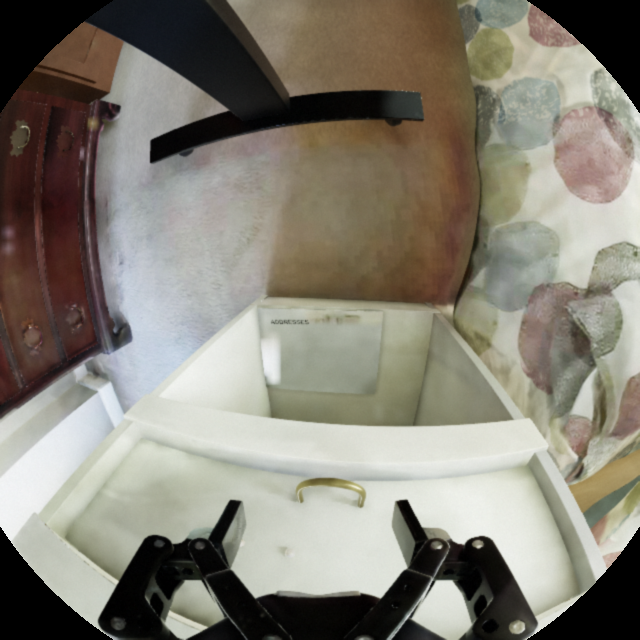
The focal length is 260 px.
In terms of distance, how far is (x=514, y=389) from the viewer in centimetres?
30.3

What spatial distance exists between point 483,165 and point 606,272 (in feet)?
0.814

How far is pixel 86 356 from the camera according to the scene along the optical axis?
59.1 centimetres

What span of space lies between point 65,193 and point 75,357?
490 millimetres

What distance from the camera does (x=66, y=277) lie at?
50.0cm

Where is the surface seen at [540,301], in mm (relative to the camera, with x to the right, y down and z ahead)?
(291, -24, 260)

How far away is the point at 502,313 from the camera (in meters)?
0.327

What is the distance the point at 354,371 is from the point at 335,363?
5.0 centimetres

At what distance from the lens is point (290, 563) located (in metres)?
0.120

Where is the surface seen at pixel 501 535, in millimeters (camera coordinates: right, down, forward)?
(136, 162, 115)

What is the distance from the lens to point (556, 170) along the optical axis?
0.637 feet

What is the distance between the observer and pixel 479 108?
0.915ft

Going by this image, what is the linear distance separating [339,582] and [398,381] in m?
0.538

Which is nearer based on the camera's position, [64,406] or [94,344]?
[94,344]

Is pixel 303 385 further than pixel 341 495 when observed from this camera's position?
Yes

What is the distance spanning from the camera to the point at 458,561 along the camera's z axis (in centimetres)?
6.5

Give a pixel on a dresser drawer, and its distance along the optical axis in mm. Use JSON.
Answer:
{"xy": [59, 191], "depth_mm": 409}

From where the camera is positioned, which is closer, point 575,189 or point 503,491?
point 503,491
